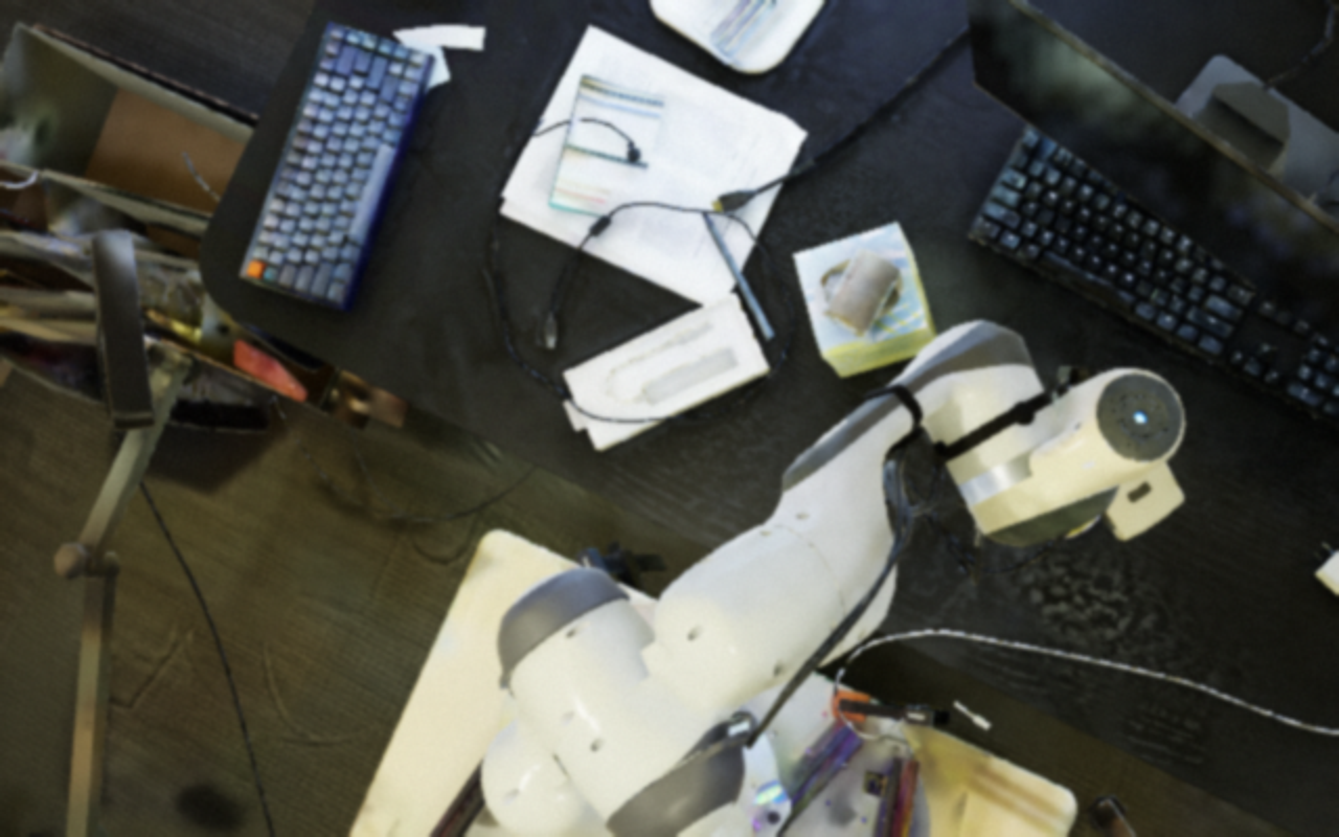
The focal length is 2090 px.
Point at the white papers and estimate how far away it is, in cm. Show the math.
Location: (693, 134)
Endpoints: (638, 202), (696, 77)
Apparent span = √((696 − 638)² + (202 − 77)²) = 138 px
Physical span ≈ 15.3 cm
Distance = focal length × physical span ÷ apparent span = 2090 × 15.3 ÷ 138 = 231.7 cm
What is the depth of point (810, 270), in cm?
212.0
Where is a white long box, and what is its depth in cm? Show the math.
Location: (657, 375)
Endpoints: (581, 409), (752, 331)
Apparent span = √((752 − 581)² + (409 − 331)²) = 188 px
Physical span ≈ 20.4 cm
Distance = focal length × physical span ÷ apparent span = 2090 × 20.4 ÷ 188 = 226.8 cm
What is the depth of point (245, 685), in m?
3.117
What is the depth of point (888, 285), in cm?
206.8
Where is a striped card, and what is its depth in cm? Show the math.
Location: (591, 174)
Endpoints: (590, 215), (623, 87)
Apparent span = √((623 − 590)² + (215 − 87)²) = 132 px
Physical span ≈ 14.6 cm
Distance = focal length × physical span ÷ apparent span = 2090 × 14.6 ÷ 132 = 231.2 cm
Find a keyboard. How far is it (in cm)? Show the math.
Location: (319, 160)
Endpoints: (294, 294), (383, 39)
Apparent span = √((383 − 294)² + (294 − 39)²) = 270 px
Physical span ≈ 30.5 cm
Distance = focal length × physical span ÷ apparent span = 2090 × 30.5 ÷ 270 = 236.1 cm
